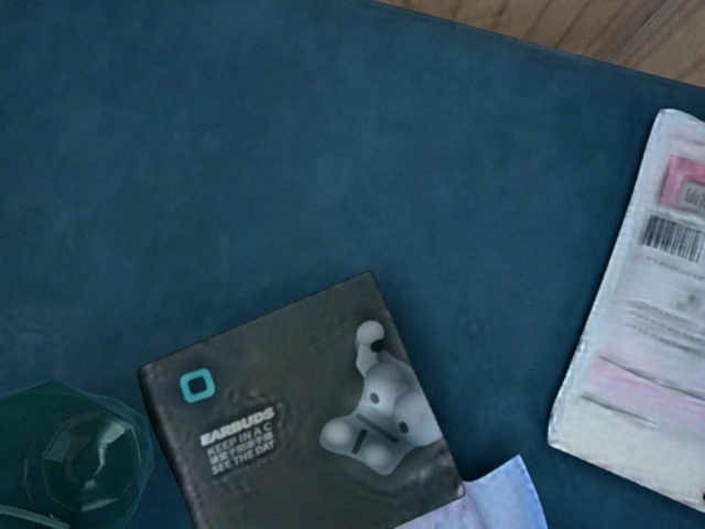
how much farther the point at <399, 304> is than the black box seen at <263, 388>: 88mm.
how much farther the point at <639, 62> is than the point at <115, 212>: 400mm.
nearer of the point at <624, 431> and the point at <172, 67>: The point at <624, 431>.
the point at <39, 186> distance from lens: 276mm.
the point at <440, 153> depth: 290mm.
